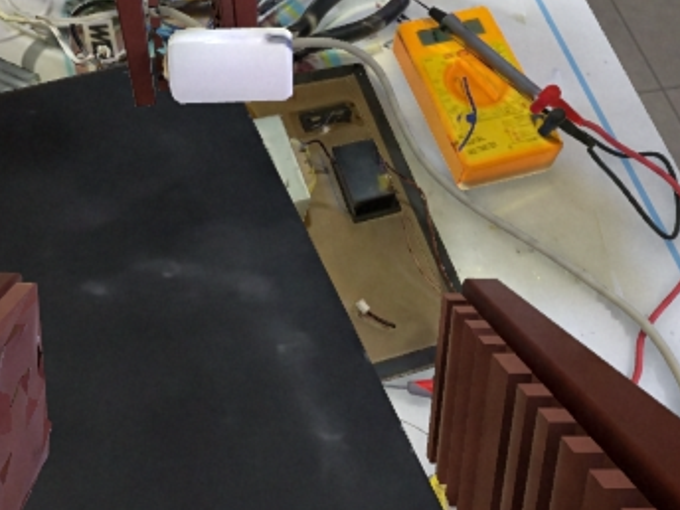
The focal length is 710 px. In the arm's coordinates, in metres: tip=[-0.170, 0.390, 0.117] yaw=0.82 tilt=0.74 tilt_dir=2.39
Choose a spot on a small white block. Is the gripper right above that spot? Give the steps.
Small white block: at (250, 70)
Where the gripper would land: (236, 483)
Error right in the image: about 0.001 m
Error up in the image: about 0.056 m
Image right, in the arm's axes = (cos(yaw), sin(yaw)) = (cos(0.82), sin(0.82)) = (0.682, 0.731)
Image up, in the arm's axes = (-sin(yaw), cos(yaw)) = (-0.731, 0.682)
Move = error right * image right + error up * image up = 0.001 * (0.682, 0.731) + 0.056 * (-0.731, 0.682) = (-0.040, 0.039) m
Goal = tip + move = (-0.170, 0.390) + (-0.040, 0.039) = (-0.210, 0.429) m
Distance to move = sqrt((-0.040)^2 + 0.039^2) = 0.056 m
Lined up (within 0.02 m)? 0.056 >= 0.02, so no
